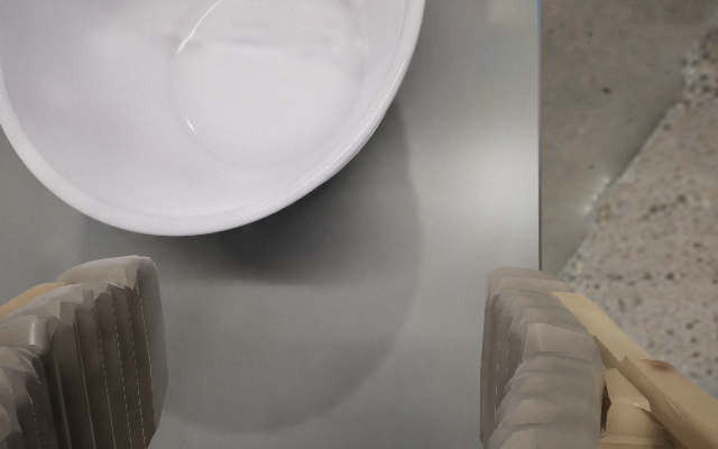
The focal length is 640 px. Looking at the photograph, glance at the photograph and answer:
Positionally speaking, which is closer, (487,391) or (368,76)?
(487,391)

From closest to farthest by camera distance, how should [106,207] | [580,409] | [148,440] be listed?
[580,409] → [148,440] → [106,207]

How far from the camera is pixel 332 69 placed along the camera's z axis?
222 millimetres

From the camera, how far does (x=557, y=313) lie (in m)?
0.081

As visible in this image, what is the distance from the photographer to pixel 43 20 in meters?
0.198

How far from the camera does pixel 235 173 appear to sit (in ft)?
0.717

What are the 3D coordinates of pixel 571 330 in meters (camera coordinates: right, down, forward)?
(0.025, 0.012, 0.076)

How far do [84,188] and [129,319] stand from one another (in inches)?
3.66

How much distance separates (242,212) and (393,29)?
0.249ft

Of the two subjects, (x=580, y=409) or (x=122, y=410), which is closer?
(x=580, y=409)

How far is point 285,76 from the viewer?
0.226 meters

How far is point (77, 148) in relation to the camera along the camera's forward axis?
0.630 feet

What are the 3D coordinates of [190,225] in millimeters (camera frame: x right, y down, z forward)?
(-43, 0, 163)

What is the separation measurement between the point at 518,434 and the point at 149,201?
156 millimetres

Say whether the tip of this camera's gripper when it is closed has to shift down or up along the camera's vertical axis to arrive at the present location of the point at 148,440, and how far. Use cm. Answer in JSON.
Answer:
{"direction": "down", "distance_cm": 1.8}

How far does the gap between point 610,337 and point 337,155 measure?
0.088 m

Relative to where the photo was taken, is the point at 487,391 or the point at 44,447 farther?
the point at 487,391

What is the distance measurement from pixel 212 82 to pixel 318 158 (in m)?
0.055

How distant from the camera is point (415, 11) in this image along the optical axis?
0.155 metres

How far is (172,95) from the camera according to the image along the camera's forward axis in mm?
232

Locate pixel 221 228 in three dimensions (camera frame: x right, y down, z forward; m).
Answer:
(-0.034, 0.001, 0.161)

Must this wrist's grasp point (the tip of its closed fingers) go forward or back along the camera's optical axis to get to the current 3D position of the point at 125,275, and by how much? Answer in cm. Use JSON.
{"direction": "back", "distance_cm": 2.3}

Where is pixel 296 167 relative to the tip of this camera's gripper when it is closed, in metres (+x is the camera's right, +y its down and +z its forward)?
(-0.014, -0.037, 0.089)

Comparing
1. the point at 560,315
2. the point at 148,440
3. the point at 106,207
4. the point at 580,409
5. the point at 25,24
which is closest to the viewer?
the point at 580,409

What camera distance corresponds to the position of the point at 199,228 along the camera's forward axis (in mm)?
162

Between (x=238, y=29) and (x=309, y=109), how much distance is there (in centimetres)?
4.1

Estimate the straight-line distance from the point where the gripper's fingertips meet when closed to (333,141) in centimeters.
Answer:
9.9
